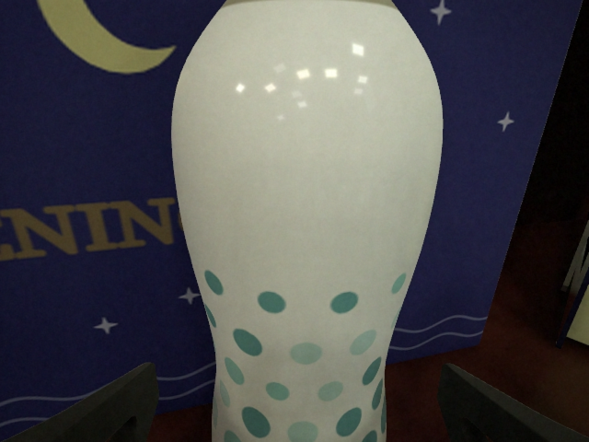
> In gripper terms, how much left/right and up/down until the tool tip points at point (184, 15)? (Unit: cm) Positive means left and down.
3.6, -11.0
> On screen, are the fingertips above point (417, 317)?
No.
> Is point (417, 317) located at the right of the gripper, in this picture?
Yes.
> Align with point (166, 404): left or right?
left
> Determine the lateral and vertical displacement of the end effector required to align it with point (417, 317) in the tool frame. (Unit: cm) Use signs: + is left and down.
-6.8, 2.9
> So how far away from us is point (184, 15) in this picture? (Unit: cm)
10.7
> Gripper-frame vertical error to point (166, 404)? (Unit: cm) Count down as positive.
5.7
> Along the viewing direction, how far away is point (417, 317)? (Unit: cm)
19.0
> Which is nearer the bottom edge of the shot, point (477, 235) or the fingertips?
The fingertips.
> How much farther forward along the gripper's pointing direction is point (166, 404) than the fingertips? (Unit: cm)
4.5
